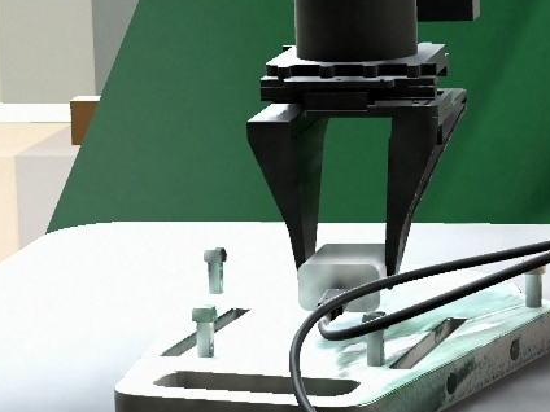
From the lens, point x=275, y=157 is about 42.4in away.
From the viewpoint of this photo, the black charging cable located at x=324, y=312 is 40.0in away.
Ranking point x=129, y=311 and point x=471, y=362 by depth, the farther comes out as point x=129, y=311.
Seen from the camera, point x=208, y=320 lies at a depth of 41.4in.
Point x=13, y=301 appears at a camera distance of 50.6in.
